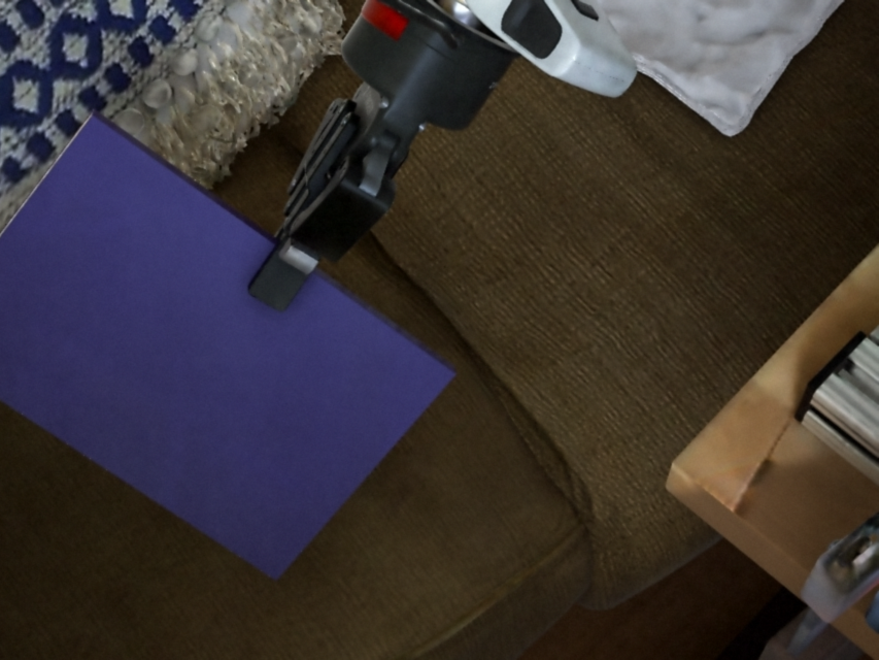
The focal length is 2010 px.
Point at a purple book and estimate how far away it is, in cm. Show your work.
Location: (267, 436)
Opposite edges: (4, 226), (362, 481)
Size in the image = sqrt((362 - 4)^2 + (481 - 226)^2) = 440 px
Actual size ≈ 23.0 cm
Distance from the camera = focal length * actual size / size in the image = 2010 * 23.0 / 440 = 105.1 cm
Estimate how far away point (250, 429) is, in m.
1.047
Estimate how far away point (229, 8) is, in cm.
124.3
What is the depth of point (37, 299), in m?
1.013
